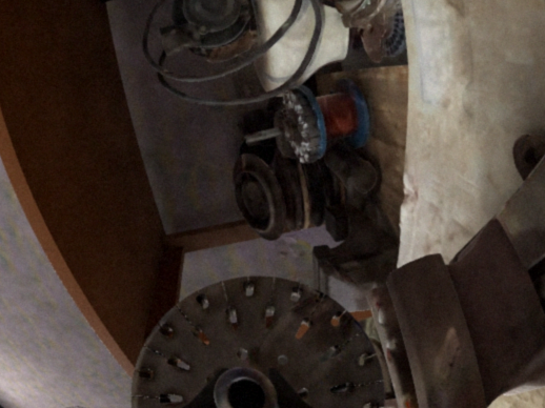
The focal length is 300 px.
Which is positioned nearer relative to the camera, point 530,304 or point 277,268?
point 530,304

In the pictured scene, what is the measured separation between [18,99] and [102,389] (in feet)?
5.522

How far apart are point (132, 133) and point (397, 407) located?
839 mm

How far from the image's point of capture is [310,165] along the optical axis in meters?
0.730

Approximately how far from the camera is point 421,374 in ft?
0.413

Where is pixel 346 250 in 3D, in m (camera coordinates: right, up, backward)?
(0.138, -0.084, -0.528)

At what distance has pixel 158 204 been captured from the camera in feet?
2.931

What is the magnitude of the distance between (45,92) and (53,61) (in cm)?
7.0

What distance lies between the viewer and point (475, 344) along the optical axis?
5.21 inches

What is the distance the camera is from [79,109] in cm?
42.8

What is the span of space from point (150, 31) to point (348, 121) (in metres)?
0.591

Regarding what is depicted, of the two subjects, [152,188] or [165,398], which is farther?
[152,188]

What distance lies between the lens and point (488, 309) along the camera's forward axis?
14.0 centimetres

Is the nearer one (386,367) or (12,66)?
(12,66)

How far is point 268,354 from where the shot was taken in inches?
5.92

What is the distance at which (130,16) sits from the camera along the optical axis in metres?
0.645

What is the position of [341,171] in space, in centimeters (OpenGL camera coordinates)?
(13.8, 6.5, -57.9)
